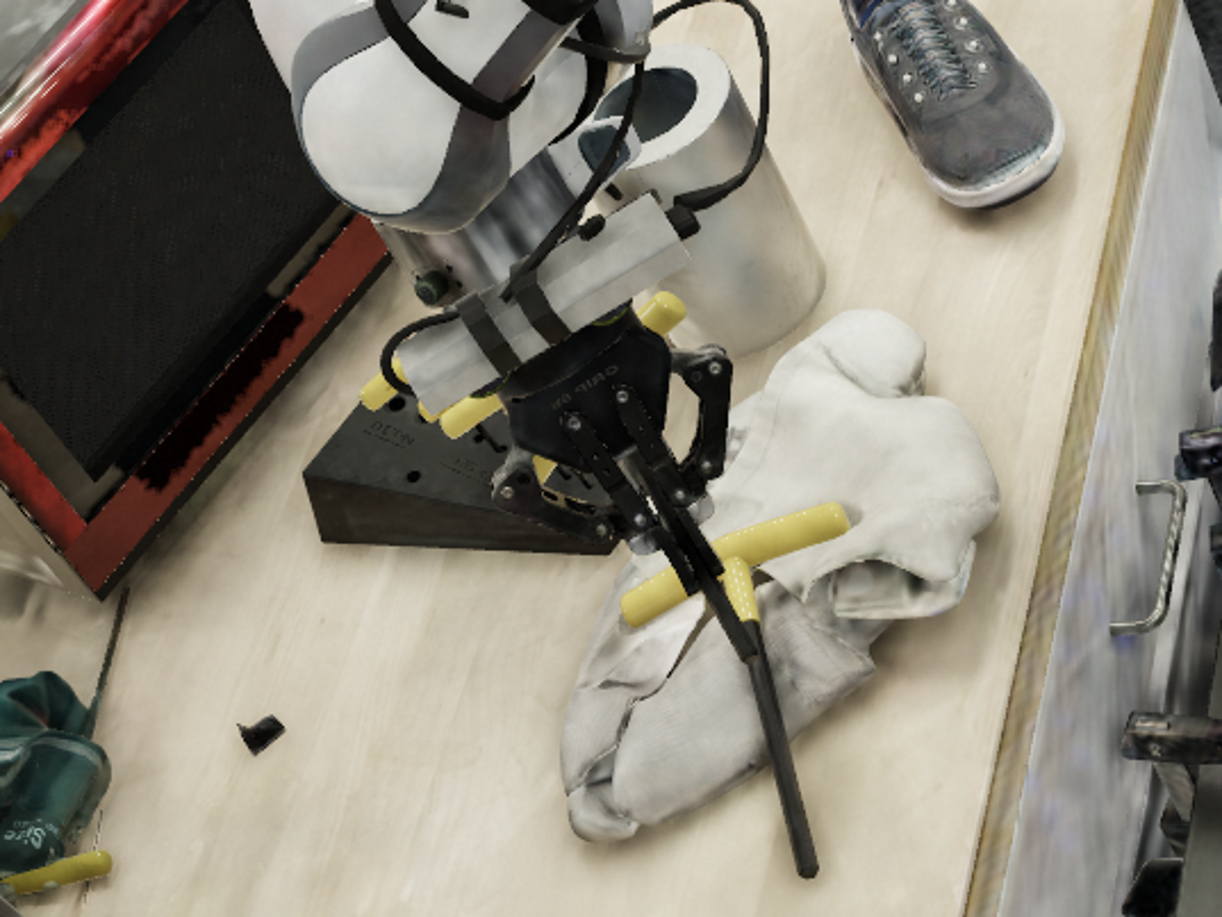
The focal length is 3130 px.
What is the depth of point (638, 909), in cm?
155.4
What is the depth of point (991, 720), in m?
1.547
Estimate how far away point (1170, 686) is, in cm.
178.0
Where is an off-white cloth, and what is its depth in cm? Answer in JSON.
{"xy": [708, 708], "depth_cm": 158.8}
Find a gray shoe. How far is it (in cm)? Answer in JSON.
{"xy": [931, 71], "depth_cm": 179.8}
